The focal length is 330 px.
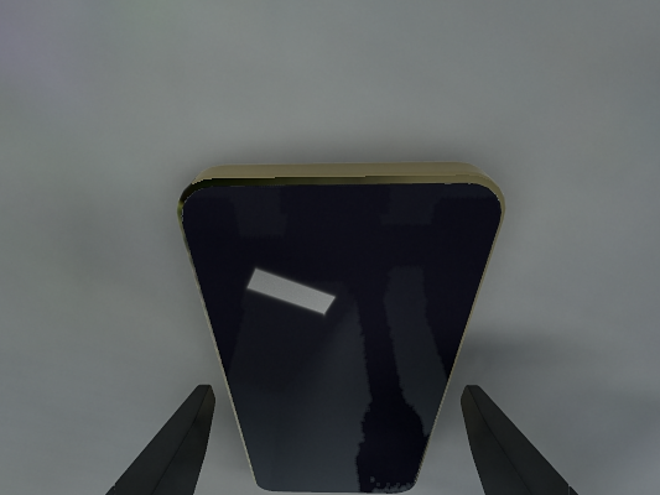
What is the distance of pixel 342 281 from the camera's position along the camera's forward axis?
0.085 metres

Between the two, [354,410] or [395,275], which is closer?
[395,275]

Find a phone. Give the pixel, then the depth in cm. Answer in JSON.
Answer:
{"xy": [370, 292], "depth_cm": 8.7}

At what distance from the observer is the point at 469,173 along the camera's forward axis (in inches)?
2.78

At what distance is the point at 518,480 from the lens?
85mm

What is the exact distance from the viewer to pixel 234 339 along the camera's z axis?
97mm

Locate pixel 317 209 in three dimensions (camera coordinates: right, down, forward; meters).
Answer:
(-0.003, -0.008, 0.073)

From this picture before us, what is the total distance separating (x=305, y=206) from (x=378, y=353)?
5.4 centimetres

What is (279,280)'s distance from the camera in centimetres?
8.5

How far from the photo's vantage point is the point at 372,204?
0.239 ft

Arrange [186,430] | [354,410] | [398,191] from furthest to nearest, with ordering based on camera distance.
[354,410], [186,430], [398,191]

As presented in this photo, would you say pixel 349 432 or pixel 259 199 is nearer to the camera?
pixel 259 199

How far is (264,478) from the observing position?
15.0cm

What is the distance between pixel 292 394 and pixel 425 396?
4.5 centimetres

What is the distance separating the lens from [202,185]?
0.232 feet

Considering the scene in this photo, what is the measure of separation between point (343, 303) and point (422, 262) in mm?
23

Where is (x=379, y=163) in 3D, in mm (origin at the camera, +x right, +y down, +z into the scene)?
(11, -19, 76)

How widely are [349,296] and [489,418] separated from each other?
0.191 ft
